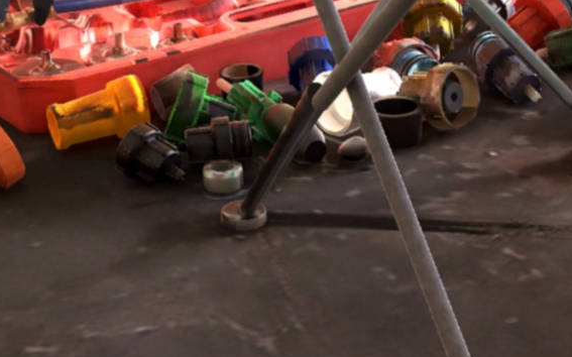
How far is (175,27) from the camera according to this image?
4.996 feet

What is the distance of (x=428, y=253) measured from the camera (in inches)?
38.06

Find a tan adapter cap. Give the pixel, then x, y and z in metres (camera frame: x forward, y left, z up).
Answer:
(438, 85), at (1.383, -0.126, 0.077)

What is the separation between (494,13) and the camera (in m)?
1.279

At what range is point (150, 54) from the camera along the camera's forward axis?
1462 mm

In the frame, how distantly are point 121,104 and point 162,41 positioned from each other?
156 mm

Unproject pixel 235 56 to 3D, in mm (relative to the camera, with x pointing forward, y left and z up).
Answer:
(1507, 45, 109)

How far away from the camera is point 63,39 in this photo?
1.563m

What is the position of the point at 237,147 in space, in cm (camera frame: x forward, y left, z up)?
(134.1, 3.9, 2.5)

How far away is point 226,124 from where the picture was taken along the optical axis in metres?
1.339

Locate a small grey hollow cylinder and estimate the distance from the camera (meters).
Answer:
(223, 176), 1.306 meters

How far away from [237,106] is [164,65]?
0.089 m

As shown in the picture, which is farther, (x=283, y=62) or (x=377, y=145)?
(x=283, y=62)

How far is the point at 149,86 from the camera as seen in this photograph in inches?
57.79

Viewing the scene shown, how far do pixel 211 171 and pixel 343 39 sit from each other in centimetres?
30.6

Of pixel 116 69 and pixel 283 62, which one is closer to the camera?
pixel 116 69

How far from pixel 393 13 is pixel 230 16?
0.651 meters

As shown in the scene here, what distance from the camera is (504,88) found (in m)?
1.457

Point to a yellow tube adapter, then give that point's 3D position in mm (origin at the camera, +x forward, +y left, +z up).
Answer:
(113, 110), at (1401, 144, 57)

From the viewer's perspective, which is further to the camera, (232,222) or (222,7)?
(222,7)
